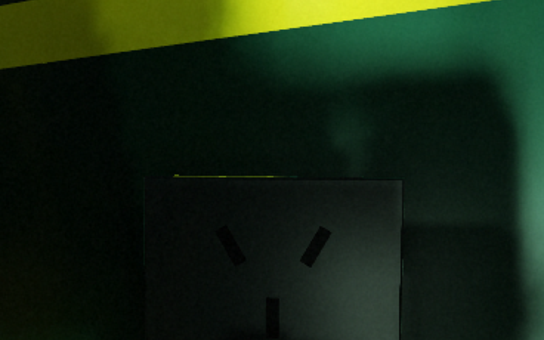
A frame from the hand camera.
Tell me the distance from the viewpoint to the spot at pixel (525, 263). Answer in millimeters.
124 mm
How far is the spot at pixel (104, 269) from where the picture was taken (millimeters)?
123 mm
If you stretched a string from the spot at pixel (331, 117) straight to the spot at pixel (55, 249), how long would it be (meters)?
0.066 m
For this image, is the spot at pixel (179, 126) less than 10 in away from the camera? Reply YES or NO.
YES
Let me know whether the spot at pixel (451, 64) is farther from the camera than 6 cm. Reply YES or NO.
YES
